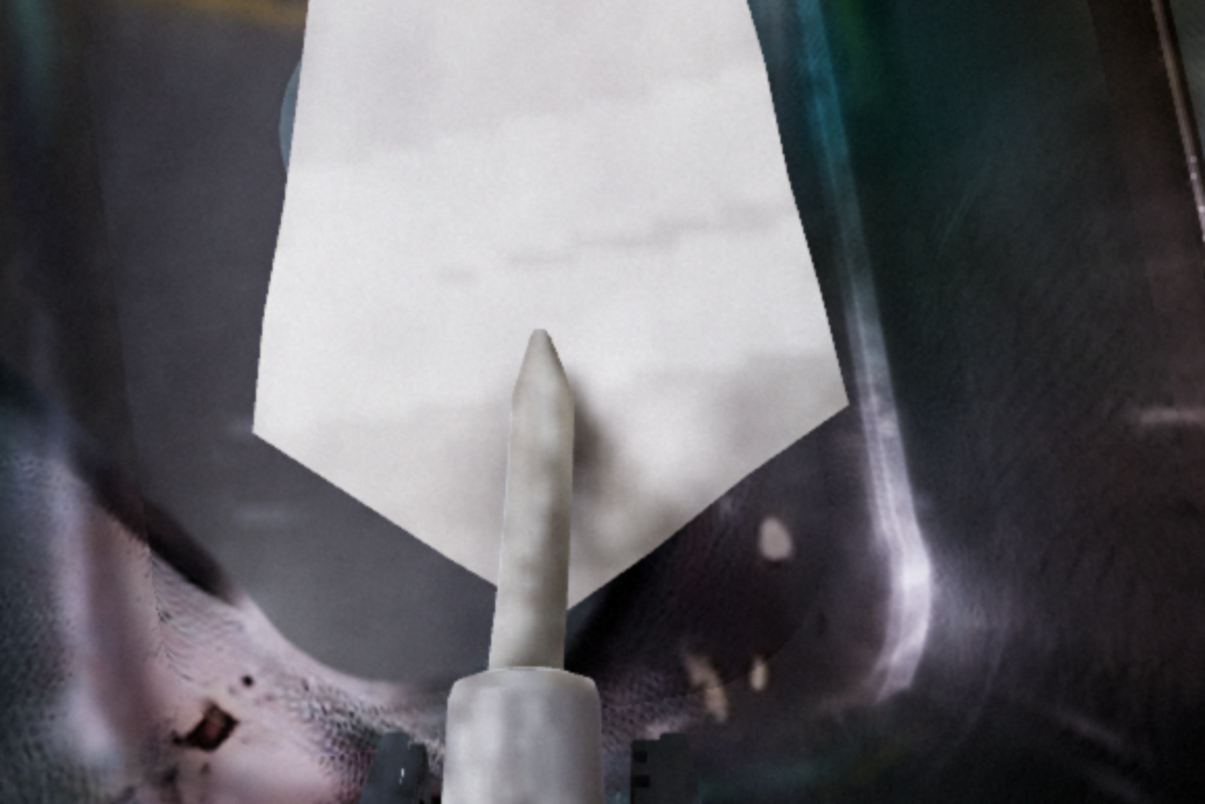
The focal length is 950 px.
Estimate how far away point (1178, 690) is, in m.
0.180
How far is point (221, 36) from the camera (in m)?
0.289
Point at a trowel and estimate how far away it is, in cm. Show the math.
Location: (529, 194)
Endpoints: (253, 418), (826, 418)
Span in the image = 826 − 253 = 573 px
Physical span ≈ 9.9 cm
Depth = focal length × physical span ÷ span in the image = 950 × 9.9 ÷ 573 = 16.4 cm
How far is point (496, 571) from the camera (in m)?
0.164
